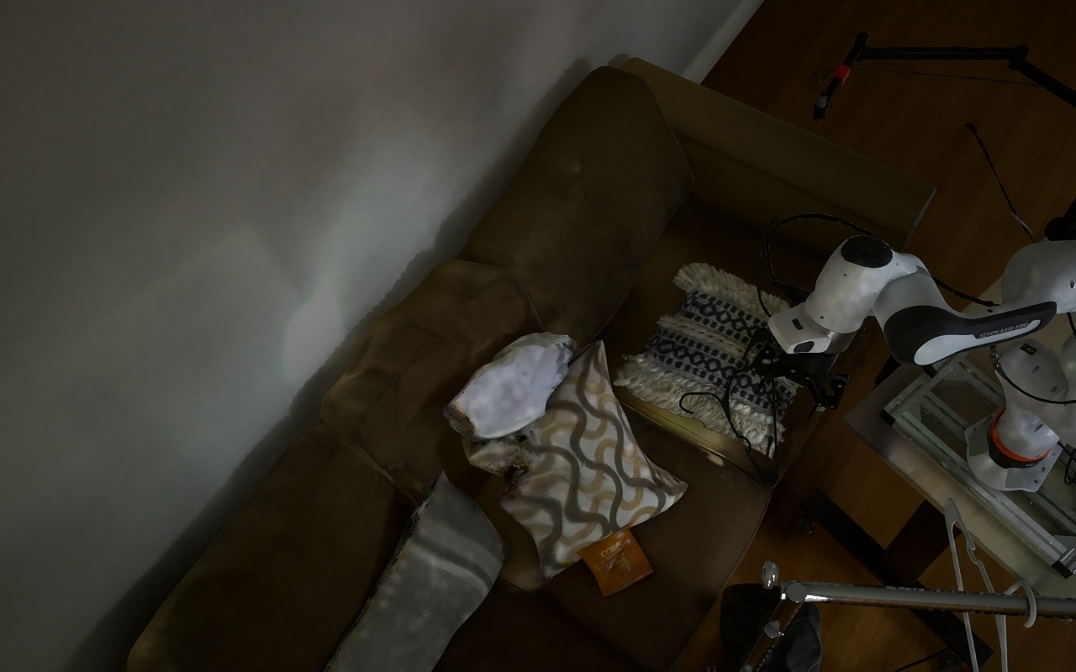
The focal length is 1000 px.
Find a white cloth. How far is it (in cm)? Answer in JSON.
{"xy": [514, 370], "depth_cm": 237.6}
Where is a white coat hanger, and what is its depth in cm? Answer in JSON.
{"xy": [954, 515], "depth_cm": 146.8}
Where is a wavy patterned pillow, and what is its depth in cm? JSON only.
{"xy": [577, 501], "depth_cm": 234.3}
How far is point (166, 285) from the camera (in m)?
1.78
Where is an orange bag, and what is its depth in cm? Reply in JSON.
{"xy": [627, 561], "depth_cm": 242.0}
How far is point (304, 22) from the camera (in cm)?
175.7
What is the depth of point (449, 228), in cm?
261.1
